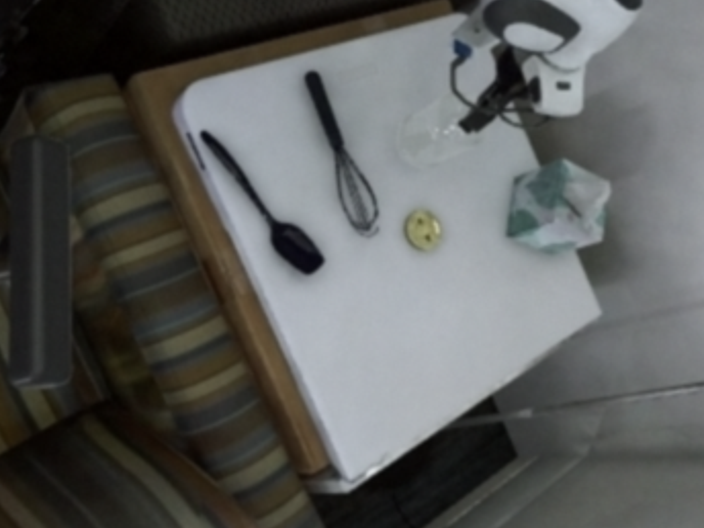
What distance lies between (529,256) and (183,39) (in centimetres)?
66.6

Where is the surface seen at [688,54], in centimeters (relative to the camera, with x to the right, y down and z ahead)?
(59.1, -36.8, 149.3)

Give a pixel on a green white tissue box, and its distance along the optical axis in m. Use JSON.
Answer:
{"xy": [561, 220], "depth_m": 1.424}

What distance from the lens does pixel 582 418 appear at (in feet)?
6.75

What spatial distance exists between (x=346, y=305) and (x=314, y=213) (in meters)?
0.14

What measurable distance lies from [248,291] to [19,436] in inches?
14.60

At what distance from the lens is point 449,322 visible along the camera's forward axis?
143.4 centimetres

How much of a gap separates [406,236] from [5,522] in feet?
2.18

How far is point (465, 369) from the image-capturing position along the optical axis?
1433 millimetres

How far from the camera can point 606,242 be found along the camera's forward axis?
180.0 centimetres

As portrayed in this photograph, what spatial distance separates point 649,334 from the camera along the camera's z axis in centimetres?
179.5

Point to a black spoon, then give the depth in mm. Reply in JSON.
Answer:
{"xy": [291, 238], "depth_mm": 1318}

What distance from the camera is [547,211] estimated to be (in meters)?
1.44

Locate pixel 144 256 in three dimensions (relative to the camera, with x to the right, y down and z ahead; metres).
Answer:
(-0.274, -0.010, 1.269)

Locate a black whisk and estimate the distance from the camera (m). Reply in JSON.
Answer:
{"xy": [320, 91], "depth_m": 1.364}

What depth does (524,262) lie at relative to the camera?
5.047 feet

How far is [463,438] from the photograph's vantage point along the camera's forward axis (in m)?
2.23
